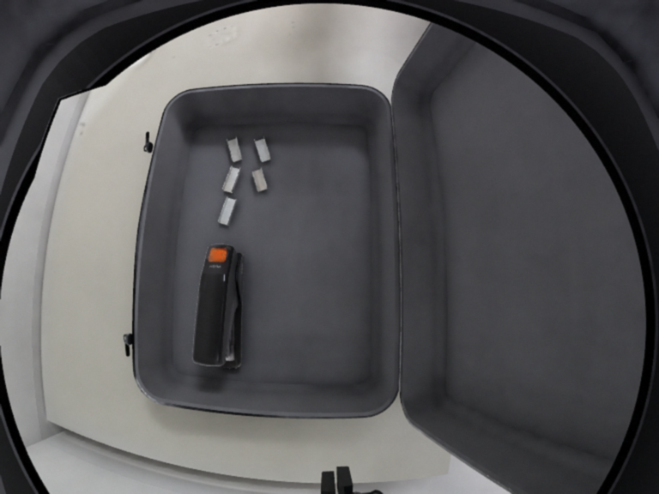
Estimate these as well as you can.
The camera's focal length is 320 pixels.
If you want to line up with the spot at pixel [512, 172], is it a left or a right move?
From the hand's current position, the spot at pixel [512, 172] is to the right.
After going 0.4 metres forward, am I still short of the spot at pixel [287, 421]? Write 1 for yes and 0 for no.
0
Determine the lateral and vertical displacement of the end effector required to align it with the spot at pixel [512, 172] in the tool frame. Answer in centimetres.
Aligning the claw with the spot at pixel [512, 172] in the tool frame takes 13.1 centimetres to the right and 19.3 centimetres up.
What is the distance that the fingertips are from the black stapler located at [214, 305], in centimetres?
Straight-line range from the fingertips to the black stapler located at [214, 305]: 18.2 centimetres.
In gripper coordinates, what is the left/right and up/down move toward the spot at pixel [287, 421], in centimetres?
To line the gripper up with the spot at pixel [287, 421] in its own frame, it should move 4.7 centimetres to the left and 5.7 centimetres down.
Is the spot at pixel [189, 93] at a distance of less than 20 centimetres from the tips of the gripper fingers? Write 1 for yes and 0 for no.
0
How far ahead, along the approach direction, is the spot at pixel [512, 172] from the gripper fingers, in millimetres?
Ignoring sideways offset, the spot at pixel [512, 172] is ahead of the fingertips along the approach axis by 29 millimetres.
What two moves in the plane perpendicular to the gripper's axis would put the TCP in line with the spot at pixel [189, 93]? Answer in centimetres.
To line the gripper up with the spot at pixel [189, 93] in its own frame, it should move 16.8 centimetres to the left and 33.1 centimetres up.
